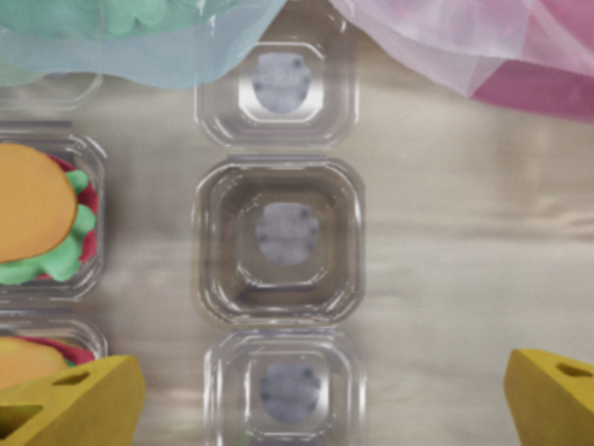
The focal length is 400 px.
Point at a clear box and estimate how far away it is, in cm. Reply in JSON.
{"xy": [324, 392], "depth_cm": 21.8}
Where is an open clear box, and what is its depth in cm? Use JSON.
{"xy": [310, 196], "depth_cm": 21.3}
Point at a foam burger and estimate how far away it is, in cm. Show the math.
Position in the image: (7, 200)
Edge pixels: (34, 149), (34, 278)
Apparent span = 278 - 149 = 129 px
Real span ≈ 6.0 cm
Distance from the camera = focal length · real span / apparent span = 400 · 6.0 / 129 = 18.6 cm
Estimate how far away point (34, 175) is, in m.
0.180
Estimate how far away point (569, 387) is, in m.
0.075
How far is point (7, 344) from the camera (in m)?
0.181
